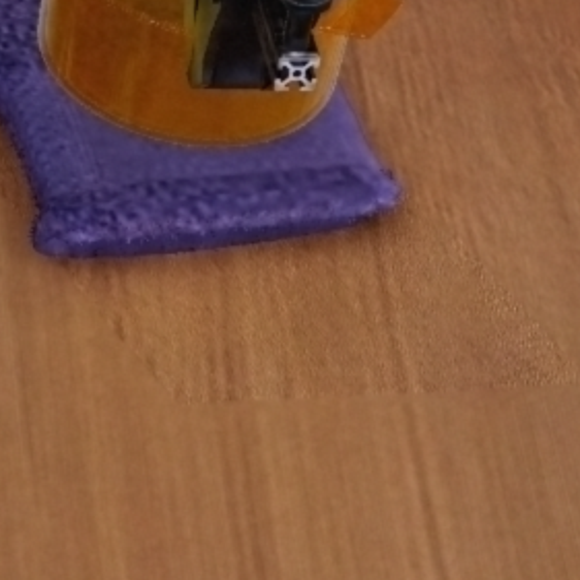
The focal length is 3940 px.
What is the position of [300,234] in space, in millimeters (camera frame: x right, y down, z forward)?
(3, -15, 1044)

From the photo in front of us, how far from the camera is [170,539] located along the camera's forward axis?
3.122 feet

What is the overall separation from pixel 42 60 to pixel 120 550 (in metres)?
0.169

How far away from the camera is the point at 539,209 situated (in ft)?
3.508

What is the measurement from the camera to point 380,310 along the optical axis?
1.027 m

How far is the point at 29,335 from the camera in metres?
0.999

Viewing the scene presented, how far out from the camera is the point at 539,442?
3.275 feet

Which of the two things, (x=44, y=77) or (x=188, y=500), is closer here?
(x=188, y=500)

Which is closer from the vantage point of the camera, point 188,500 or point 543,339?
point 188,500

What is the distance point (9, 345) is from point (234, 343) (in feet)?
0.191

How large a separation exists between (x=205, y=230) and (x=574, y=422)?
0.109 m

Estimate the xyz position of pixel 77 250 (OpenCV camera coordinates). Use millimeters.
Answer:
(-55, -10, 1022)

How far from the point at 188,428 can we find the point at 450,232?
11.2 centimetres

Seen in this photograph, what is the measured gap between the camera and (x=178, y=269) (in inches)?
40.44

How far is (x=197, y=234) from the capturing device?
1.032 metres

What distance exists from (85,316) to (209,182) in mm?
55

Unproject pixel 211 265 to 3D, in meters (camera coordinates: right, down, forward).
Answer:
(-0.020, -0.006, 1.030)

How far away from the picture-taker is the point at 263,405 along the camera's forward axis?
993 millimetres

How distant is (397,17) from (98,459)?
21.1 centimetres

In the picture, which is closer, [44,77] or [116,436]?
[116,436]

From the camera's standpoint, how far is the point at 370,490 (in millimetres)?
976
